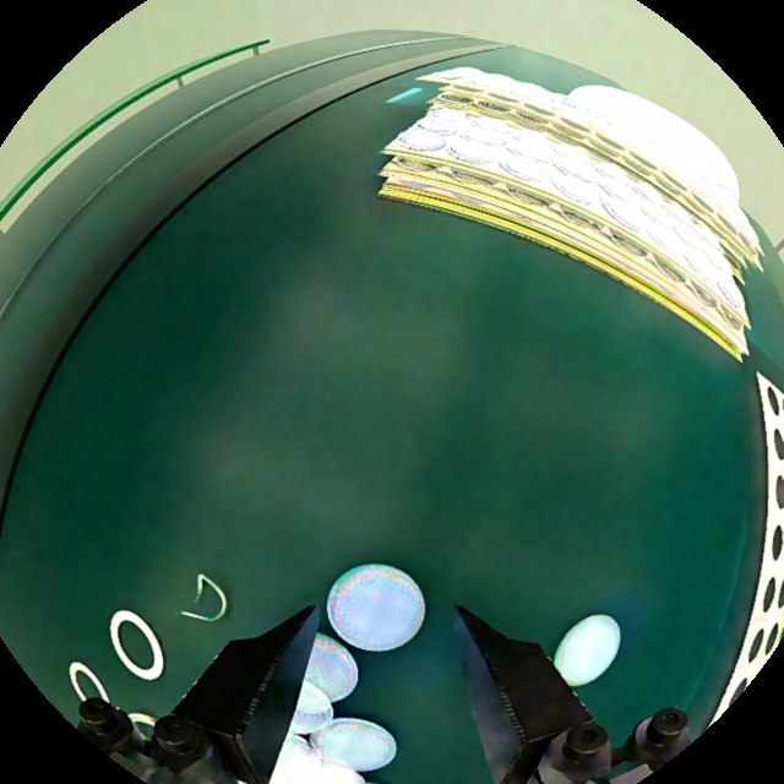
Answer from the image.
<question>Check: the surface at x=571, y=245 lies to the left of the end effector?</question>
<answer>No</answer>
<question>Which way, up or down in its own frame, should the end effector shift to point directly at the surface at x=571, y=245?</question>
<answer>Up</answer>
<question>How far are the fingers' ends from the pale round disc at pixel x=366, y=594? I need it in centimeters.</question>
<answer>Approx. 1 centimeter</answer>
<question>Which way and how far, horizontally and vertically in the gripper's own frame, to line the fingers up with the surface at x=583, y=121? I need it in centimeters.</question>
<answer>Right: 16 centimeters and up: 30 centimeters</answer>
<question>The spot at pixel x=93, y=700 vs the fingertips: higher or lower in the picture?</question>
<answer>Lower</answer>
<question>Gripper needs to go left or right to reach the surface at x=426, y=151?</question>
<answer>Right</answer>
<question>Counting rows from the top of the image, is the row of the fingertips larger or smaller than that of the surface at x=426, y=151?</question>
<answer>Larger</answer>
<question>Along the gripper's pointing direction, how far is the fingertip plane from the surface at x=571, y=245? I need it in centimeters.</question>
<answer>Approx. 5 centimeters</answer>
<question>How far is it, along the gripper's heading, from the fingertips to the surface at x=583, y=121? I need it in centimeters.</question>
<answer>Approx. 5 centimeters</answer>
